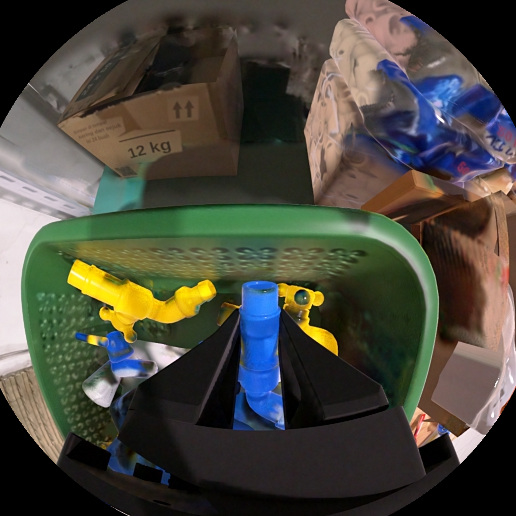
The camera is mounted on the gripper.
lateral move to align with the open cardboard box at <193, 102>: 73 mm to the left
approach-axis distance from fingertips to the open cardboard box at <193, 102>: 135 mm
